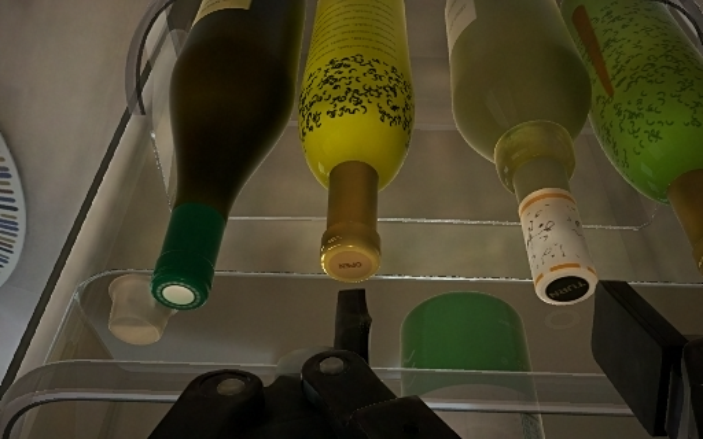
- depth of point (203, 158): 0.336 metres
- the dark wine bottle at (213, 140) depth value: 0.342 metres
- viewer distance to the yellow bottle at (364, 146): 0.339 metres
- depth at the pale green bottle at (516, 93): 0.360 metres
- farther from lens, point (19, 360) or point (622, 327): Point (19, 360)
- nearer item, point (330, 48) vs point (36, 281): Point (330, 48)
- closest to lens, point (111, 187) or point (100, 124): Point (111, 187)
